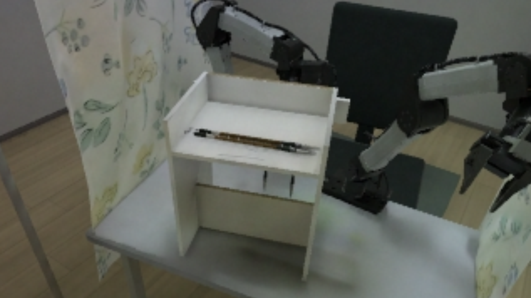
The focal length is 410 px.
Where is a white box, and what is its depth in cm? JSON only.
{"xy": [215, 99], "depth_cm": 100.6}
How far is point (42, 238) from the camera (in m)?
2.08
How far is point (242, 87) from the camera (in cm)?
97.1
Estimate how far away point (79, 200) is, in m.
2.31
